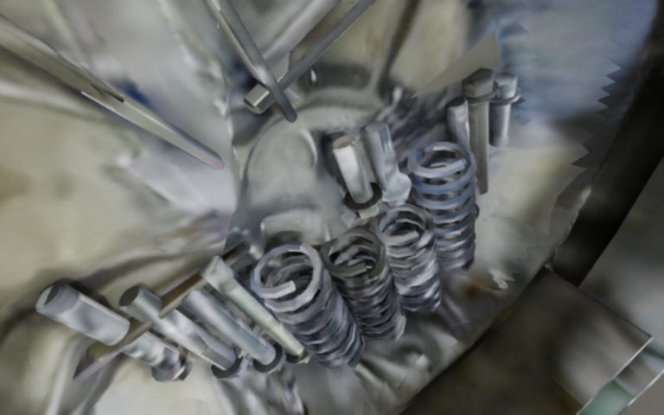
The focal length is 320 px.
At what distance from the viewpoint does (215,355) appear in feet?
0.252

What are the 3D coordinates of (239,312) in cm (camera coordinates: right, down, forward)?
(-2.2, 2.6, 7.9)

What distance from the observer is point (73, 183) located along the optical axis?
0.048 m

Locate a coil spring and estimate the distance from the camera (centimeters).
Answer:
(313, 348), 8.4 centimeters

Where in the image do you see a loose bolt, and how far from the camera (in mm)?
(380, 137), 67 mm

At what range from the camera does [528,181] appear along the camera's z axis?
97 mm

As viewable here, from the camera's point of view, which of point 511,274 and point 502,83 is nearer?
point 502,83

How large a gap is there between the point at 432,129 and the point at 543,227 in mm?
49

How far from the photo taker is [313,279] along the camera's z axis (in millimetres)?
69

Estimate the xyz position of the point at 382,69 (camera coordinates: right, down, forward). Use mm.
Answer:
(10, -28, 65)

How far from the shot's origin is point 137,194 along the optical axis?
0.175ft

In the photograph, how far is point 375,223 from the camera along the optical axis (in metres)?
0.084

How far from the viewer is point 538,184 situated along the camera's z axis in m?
0.096

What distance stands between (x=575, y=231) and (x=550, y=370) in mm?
41

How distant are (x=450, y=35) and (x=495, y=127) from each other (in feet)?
0.101

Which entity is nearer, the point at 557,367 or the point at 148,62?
the point at 148,62

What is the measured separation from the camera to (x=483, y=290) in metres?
0.106

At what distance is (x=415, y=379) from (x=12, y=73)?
0.366 ft

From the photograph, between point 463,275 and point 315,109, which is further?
point 463,275
